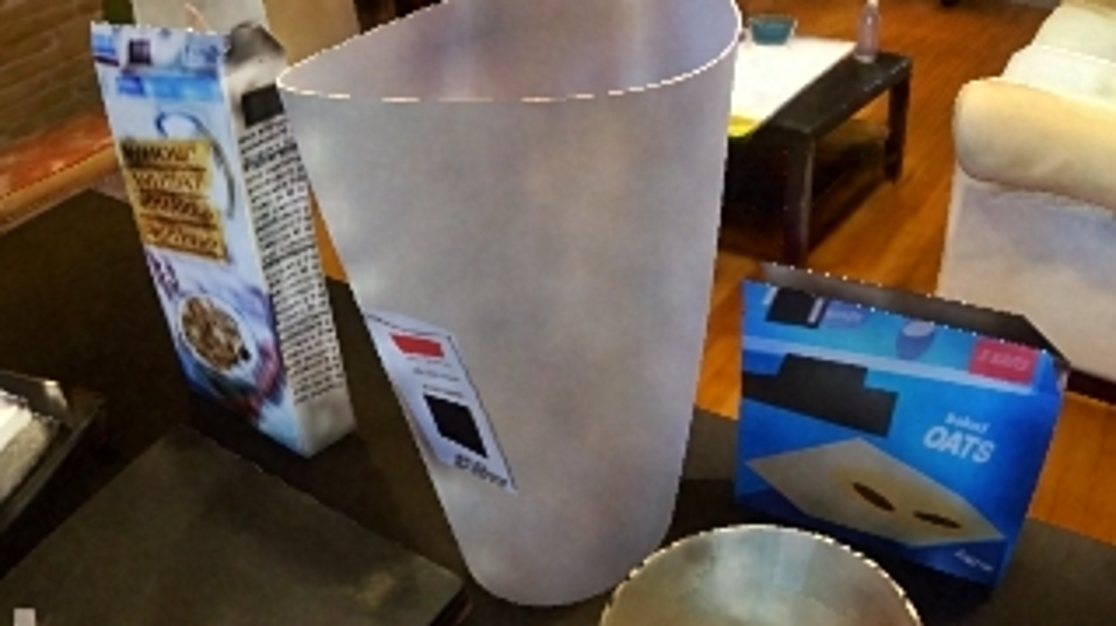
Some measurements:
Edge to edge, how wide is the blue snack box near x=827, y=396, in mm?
The physical width of the blue snack box near x=827, y=396 comes out to 184 mm.
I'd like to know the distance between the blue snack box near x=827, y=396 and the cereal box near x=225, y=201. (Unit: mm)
Going straight from the blue snack box near x=827, y=396 to the cereal box near x=225, y=201 covers 390 mm.
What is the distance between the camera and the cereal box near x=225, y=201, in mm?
The cereal box near x=225, y=201 sits 518 mm from the camera.
